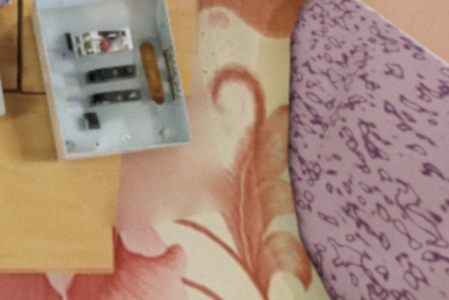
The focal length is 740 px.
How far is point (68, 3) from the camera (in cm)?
121.1
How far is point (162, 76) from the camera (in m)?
1.285
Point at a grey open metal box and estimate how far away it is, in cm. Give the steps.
Location: (87, 91)
Edge pixels: (43, 82), (176, 57)
Span in the image = sqrt((176 - 43)^2 + (82 - 57)^2) = 135 px
Real span: about 21.8 cm
Distance from the camera = focal length * real span / span in the image = 740 * 21.8 / 135 = 119.5 cm
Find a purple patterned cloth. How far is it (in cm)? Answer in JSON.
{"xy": [444, 178], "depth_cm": 139.5}
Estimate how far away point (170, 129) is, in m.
1.291
